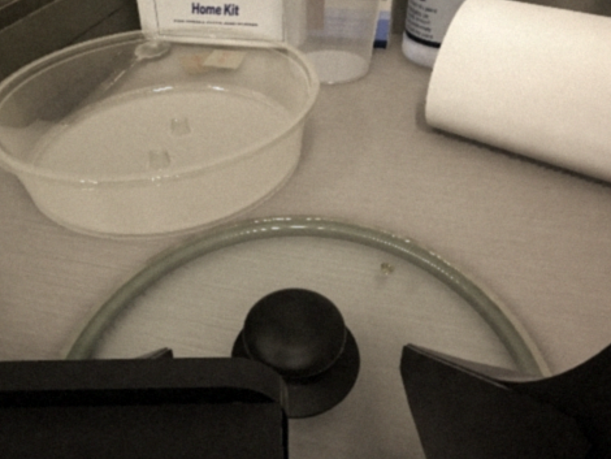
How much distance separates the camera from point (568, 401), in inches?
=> roughly 3.0 inches
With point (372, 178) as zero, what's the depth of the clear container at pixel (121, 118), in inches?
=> roughly 2.7 inches
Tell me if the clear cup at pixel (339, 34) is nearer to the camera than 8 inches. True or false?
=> false
